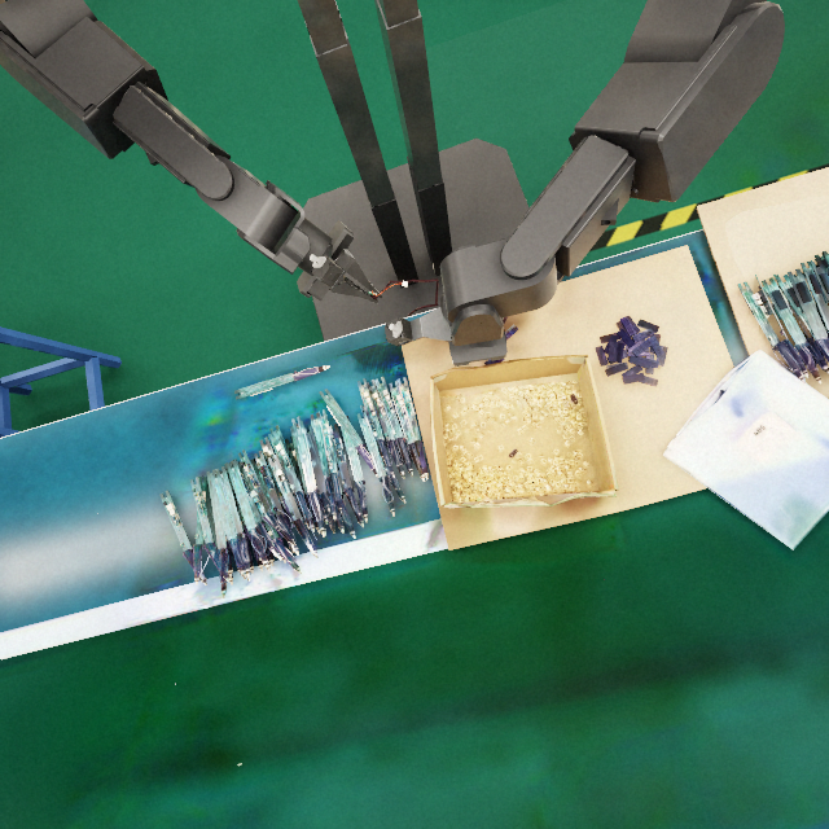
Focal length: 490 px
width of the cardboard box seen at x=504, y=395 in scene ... 8.5 inches
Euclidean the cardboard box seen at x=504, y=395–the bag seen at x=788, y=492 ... 14.6 inches
